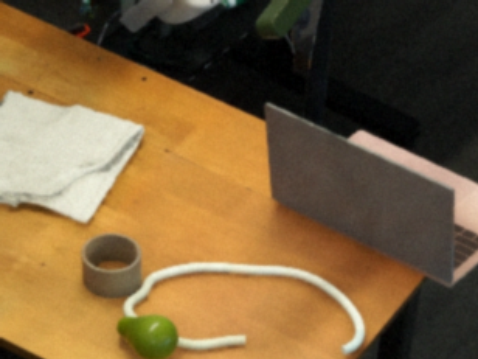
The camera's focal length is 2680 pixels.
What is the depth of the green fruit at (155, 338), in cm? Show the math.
Actual size ≈ 8.0 cm
Opposite edges: (122, 338), (178, 338)
Size in the image = 178 − 122 = 56 px
Distance = focal length × actual size / size in the image = 2680 × 8.0 / 56 = 382.9 cm
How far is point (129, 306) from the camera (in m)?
3.703
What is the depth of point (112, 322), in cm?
369.6
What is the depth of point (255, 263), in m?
3.809
